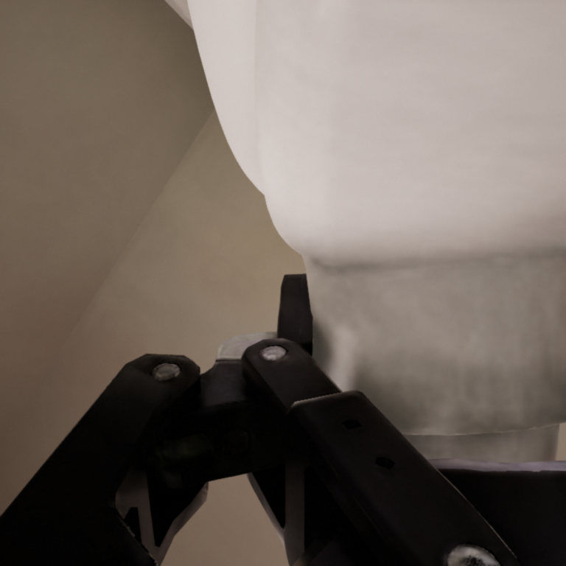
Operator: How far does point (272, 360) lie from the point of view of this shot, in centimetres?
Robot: 11.8 centimetres from the camera.
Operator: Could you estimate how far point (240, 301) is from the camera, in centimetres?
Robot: It's 114.8 centimetres away.
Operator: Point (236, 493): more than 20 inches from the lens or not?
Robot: yes
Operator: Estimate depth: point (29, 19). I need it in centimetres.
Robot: About 100.2 centimetres from the camera.
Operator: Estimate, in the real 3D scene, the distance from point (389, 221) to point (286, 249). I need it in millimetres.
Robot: Estimated: 1041 millimetres.
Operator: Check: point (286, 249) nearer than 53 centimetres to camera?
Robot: no
